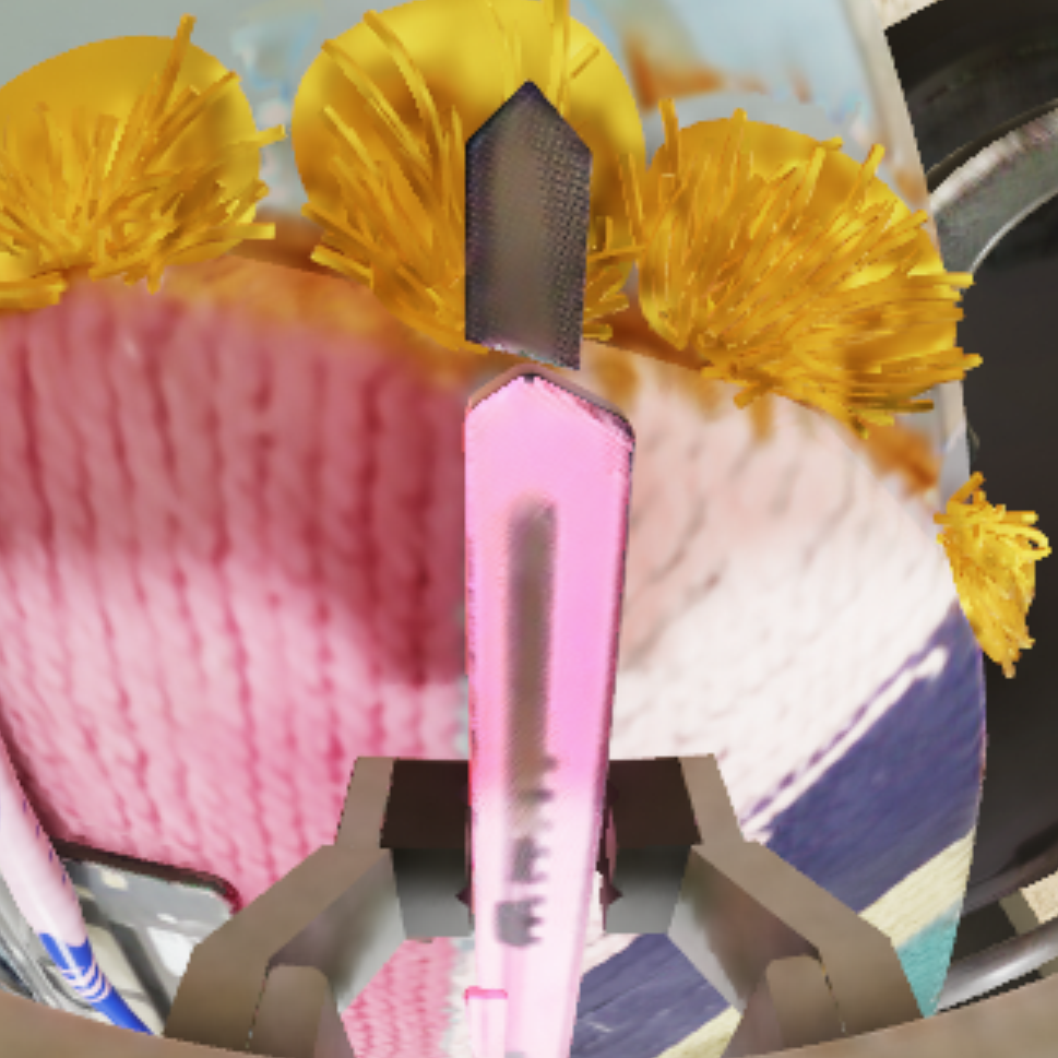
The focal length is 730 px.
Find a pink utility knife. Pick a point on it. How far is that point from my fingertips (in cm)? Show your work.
Where the fingertips would meet: pixel (534, 788), depth: about 9.2 cm
Pink utility knife: pixel (561, 535), depth: about 6.9 cm
Forward = object depth - fingertip depth = 6.9 - 9.2 = -2.3 cm
Right of the fingertips: about 0.2 cm
Down from the fingertips: about -3.5 cm
Distance = sqrt(forward^2 + right^2 + down^2) = sqrt((-2.3)^2 + 0.2^2 + (-3.5)^2) = 4.2 cm
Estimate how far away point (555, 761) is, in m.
0.080
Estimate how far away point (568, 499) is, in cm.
6.8
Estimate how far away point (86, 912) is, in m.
0.128
